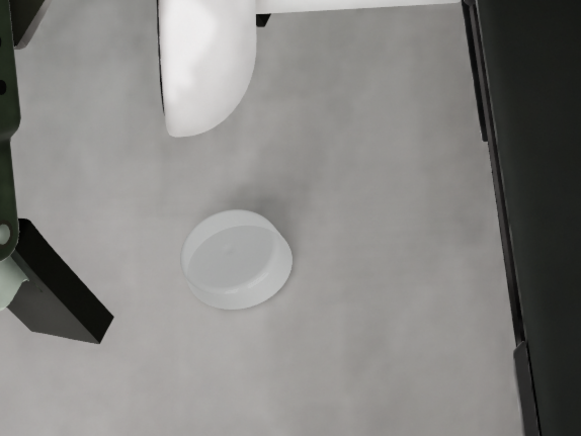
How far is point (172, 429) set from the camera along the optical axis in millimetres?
407

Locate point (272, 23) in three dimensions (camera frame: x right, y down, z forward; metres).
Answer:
(-0.005, -0.056, 0.477)

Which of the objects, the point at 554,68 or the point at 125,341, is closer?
the point at 554,68

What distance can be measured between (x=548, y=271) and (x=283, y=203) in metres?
0.288

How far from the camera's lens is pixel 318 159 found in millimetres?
442

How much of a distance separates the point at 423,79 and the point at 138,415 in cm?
11.9

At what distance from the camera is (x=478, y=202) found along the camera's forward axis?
0.416 m

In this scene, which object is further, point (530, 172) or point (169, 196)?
point (169, 196)

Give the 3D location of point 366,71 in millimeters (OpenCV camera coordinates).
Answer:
(21, -40, 454)

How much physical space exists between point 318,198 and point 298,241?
0.045ft

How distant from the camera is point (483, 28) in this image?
6.67 inches

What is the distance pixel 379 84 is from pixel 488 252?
0.220 feet

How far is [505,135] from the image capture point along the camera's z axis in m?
0.161

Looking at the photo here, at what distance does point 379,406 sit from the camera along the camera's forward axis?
0.392 metres

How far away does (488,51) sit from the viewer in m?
0.168

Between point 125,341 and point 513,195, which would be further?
point 125,341

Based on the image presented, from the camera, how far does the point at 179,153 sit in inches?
18.08
